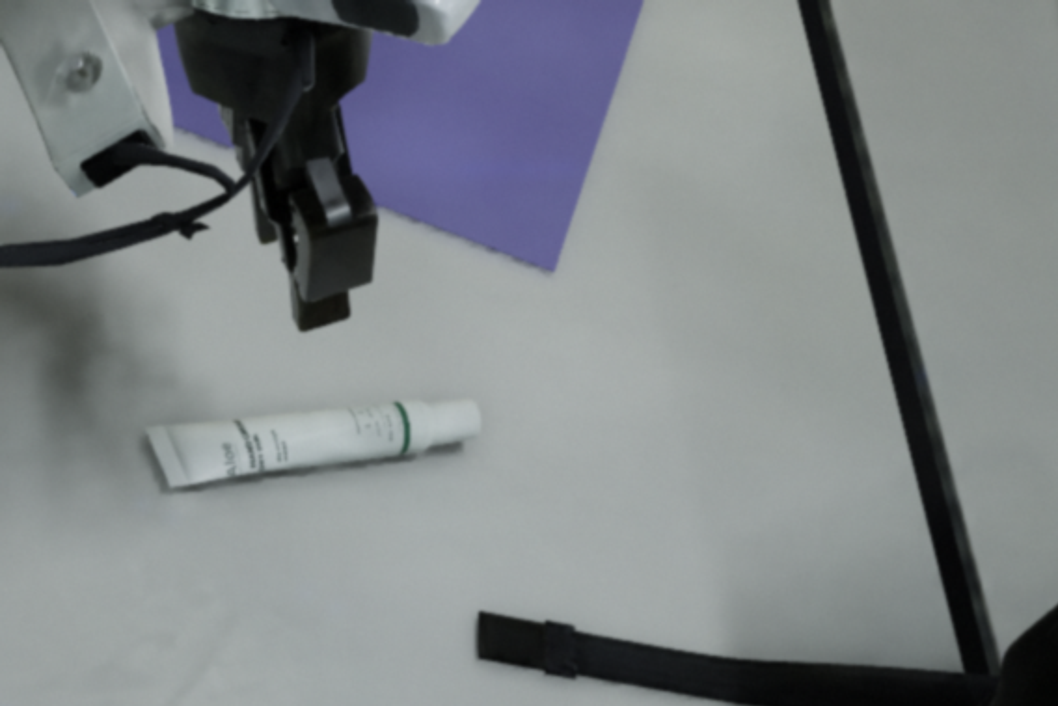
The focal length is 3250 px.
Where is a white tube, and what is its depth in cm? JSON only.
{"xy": [198, 449], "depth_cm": 132.2}
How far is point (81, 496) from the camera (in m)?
1.299
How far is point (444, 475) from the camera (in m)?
1.375
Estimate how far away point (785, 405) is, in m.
1.482
